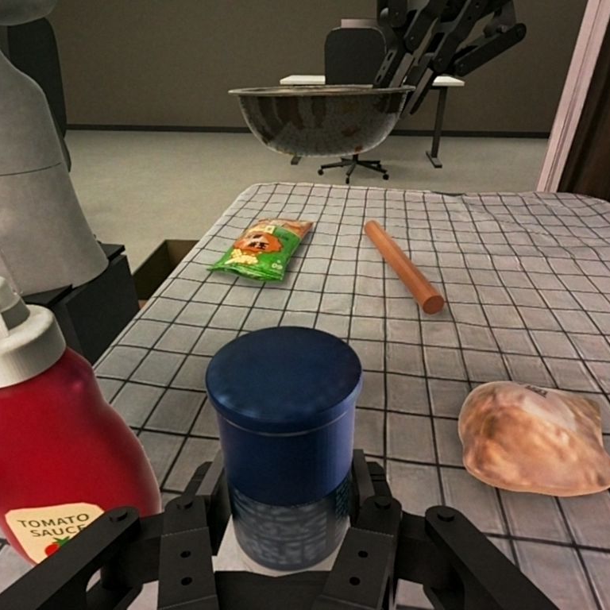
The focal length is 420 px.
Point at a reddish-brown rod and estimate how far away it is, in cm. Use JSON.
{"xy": [381, 240], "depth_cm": 59.5}
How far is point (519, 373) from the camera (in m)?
0.388
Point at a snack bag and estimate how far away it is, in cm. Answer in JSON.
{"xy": [262, 250], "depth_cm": 55.1}
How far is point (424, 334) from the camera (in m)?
0.439
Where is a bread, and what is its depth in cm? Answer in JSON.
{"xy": [519, 420], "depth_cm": 28.5}
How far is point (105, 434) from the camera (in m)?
0.201
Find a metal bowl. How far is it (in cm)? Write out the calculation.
Location: (344, 128)
Edges: (247, 123), (397, 119)
Span in pixels = √((397 − 247)² + (123 − 119)²) = 150 px
Actual span ≈ 10.4 cm
Distance from the camera = focal length × actual span / span in pixels = 420 × 10.4 / 150 = 29.1 cm
